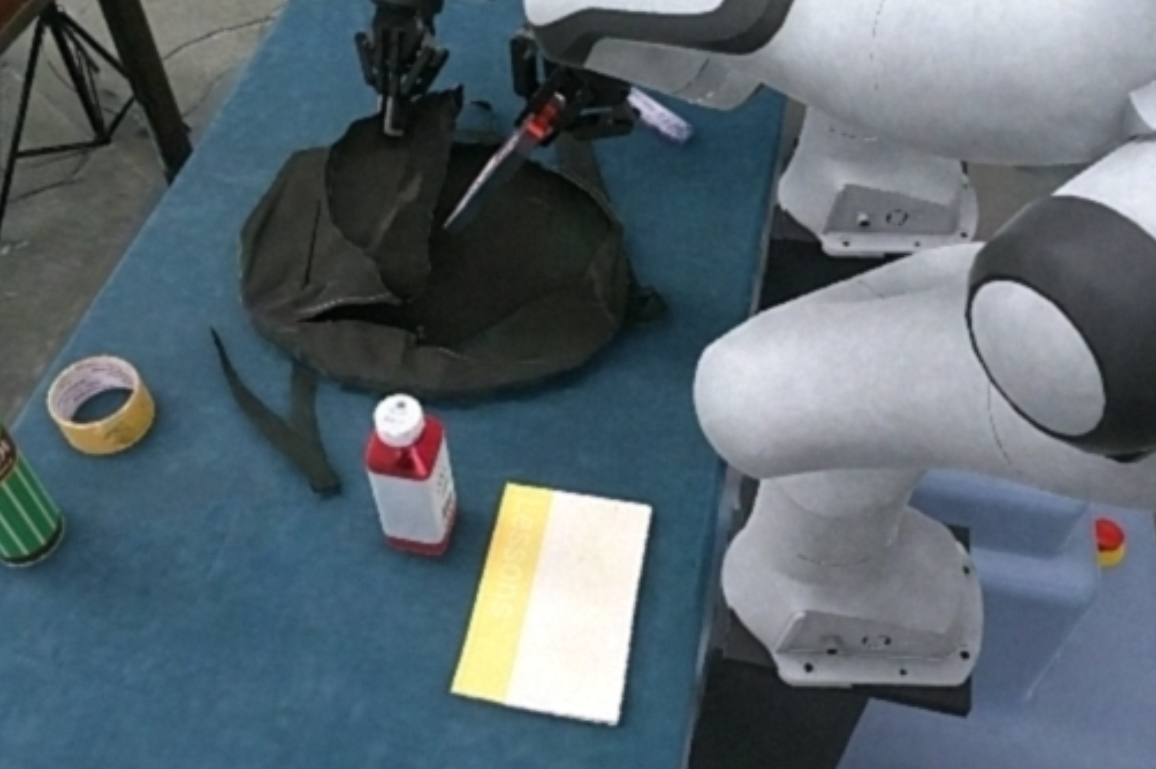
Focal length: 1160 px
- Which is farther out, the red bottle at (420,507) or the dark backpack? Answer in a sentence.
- The dark backpack is further away.
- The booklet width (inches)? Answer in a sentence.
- That'd be about 5.5 inches.
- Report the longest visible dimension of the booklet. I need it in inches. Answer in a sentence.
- It measures roughly 8.2 inches.
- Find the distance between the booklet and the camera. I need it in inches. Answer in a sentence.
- That's 41.2 inches.
